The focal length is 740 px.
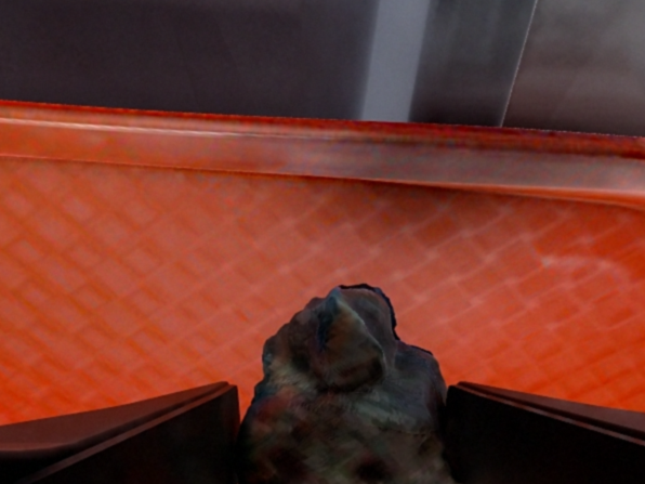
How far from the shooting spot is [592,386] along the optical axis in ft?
0.563

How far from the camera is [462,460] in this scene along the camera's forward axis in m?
0.092

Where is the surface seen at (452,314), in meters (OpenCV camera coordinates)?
(0.028, 0.015, 0.158)

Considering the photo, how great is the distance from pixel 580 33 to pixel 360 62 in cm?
6.7

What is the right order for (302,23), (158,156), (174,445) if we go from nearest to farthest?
(174,445)
(158,156)
(302,23)

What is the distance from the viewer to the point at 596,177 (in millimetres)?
118

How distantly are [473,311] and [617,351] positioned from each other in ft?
0.116

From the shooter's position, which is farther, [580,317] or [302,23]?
[302,23]

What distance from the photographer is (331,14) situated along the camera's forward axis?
18.3 centimetres

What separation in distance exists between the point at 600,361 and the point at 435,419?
0.296 ft

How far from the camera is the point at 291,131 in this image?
114 mm

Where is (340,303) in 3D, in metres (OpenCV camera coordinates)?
(0.002, 0.008, 0.093)

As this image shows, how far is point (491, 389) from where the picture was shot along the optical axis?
0.281 ft

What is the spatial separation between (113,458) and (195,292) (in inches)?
4.35

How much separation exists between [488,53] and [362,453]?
71mm

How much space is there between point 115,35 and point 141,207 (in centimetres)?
7.0

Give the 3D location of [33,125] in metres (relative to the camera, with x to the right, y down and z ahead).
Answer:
(-0.045, -0.018, 0.113)

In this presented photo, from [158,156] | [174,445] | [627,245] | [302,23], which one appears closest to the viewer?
[174,445]

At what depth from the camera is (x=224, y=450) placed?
8.7 centimetres

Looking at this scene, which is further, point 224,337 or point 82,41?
point 82,41

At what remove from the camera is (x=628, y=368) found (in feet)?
0.550

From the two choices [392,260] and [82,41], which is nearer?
[392,260]

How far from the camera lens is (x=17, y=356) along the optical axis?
0.551 ft
